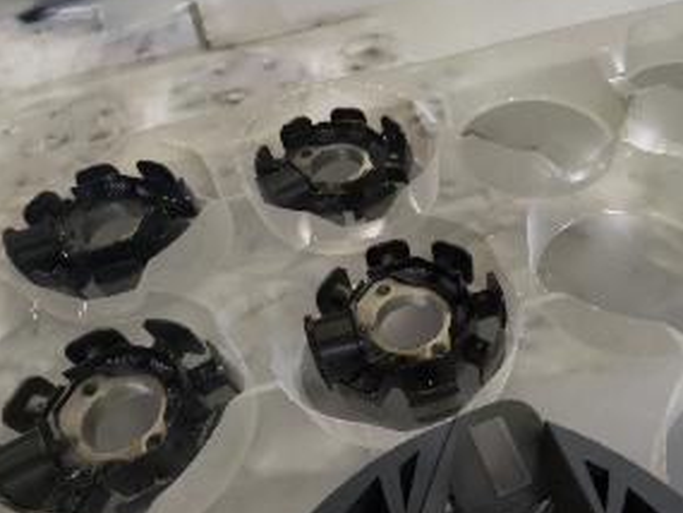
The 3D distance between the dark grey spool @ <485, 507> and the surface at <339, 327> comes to 11.8cm.
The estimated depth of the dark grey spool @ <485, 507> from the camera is 10.5cm.
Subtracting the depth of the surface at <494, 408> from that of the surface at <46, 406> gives 10.7cm.
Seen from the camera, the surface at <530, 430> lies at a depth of 11.4cm.
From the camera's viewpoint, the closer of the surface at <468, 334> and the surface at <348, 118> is the surface at <468, 334>.
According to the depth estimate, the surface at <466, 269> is 23.8cm from the camera.
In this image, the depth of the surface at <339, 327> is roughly 21.6cm.
